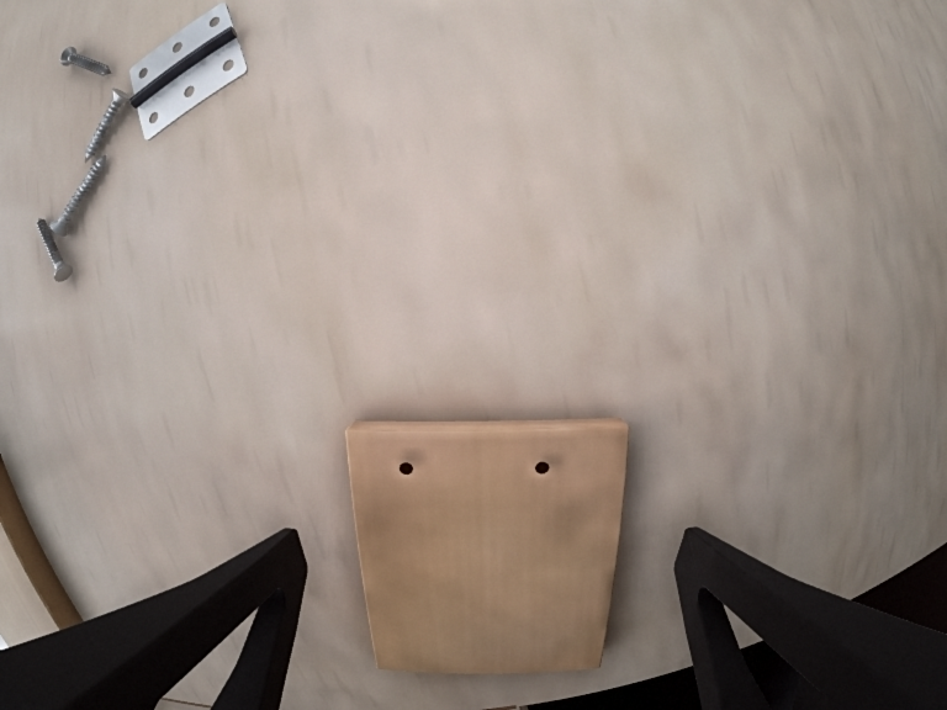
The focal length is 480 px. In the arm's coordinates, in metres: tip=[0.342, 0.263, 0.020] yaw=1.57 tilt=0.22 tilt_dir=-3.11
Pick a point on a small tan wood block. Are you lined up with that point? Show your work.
Small tan wood block: pixel (537, 530)
Where the gripper would land: (491, 534)
Gap right in the picture ≈ 0.011 m
Gap up in the picture ≈ 0.001 m
Picture right, in the arm's axes = (cos(yaw), sin(yaw)) = (cos(1.57), sin(1.57)) = (0.001, 1.000)
Picture up, in the arm's axes = (-sin(yaw), cos(yaw)) = (-1.000, 0.001)
Move = gap right * picture right + gap up * picture up = 0.011 * (0.001, 1.000) + 0.001 * (-1.000, 0.001) = (-0.001, 0.011) m
Target = tip + move = (0.342, 0.263) + (-0.001, 0.011) = (0.341, 0.274) m
Length of the move = sqrt((-0.001)^2 + 0.011^2) = 0.011 m
Lined up (within 0.02 m)? 0.011 < 0.02, so yes
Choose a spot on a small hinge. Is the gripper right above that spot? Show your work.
Small hinge: pixel (170, 102)
Where the gripper would land: (491, 534)
Gap right in the picture ≈ -0.092 m
Gap up in the picture ≈ 0.119 m
Picture right, in the arm's axes = (cos(yaw), sin(yaw)) = (cos(1.57), sin(1.57)) = (0.001, 1.000)
Picture up, in the arm's axes = (-sin(yaw), cos(yaw)) = (-1.000, 0.001)
Move = gap right * picture right + gap up * picture up = -0.092 * (0.001, 1.000) + 0.119 * (-1.000, 0.001) = (-0.119, -0.092) m
Target = tip + move = (0.342, 0.263) + (-0.119, -0.092) = (0.223, 0.171) m
Length of the move = sqrt((-0.119)^2 + (-0.092)^2) = 0.150 m
Lined up (within 0.02 m)? 0.150 >= 0.02, so no
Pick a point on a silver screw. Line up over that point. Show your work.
Silver screw: pixel (115, 104)
Where the gripper would land: (491, 534)
Gap right in the picture ≈ -0.113 m
Gap up in the picture ≈ 0.122 m
Picture right, in the arm's axes = (cos(yaw), sin(yaw)) = (cos(1.57), sin(1.57)) = (0.001, 1.000)
Picture up, in the arm's axes = (-sin(yaw), cos(yaw)) = (-1.000, 0.001)
Move = gap right * picture right + gap up * picture up = -0.113 * (0.001, 1.000) + 0.122 * (-1.000, 0.001) = (-0.122, -0.113) m
Target = tip + move = (0.342, 0.263) + (-0.122, -0.113) = (0.220, 0.150) m
Length of the move = sqrt((-0.122)^2 + (-0.113)^2) = 0.166 m
Lined up to begin with (within 0.02 m)? 0.166 >= 0.02, so no
